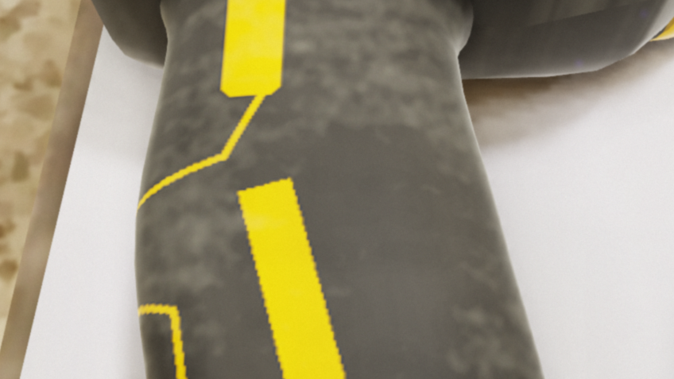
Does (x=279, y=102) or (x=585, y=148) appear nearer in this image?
(x=279, y=102)

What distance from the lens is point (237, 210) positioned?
0.362 feet

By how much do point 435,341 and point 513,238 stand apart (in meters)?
0.058

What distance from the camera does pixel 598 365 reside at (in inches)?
5.94

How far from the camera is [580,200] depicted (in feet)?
0.531

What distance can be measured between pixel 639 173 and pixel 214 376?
0.090 meters

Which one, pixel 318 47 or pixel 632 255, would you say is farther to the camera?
pixel 632 255

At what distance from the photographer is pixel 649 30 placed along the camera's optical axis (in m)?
0.148

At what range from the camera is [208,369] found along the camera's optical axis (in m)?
0.106

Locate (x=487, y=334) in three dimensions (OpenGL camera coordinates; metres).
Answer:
(0.017, -0.016, -0.107)

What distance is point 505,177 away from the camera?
0.164m

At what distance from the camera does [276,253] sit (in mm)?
108

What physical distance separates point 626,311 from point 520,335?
50 mm

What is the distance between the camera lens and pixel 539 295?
0.510 ft

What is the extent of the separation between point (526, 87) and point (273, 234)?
0.077 meters

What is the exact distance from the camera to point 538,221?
0.161 m

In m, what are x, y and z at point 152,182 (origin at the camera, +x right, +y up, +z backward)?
(-0.022, 0.001, -0.118)

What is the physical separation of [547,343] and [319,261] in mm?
59

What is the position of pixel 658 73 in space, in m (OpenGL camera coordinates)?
(0.057, 0.021, -0.171)

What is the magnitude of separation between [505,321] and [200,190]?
3.8cm

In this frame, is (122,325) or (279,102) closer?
(279,102)
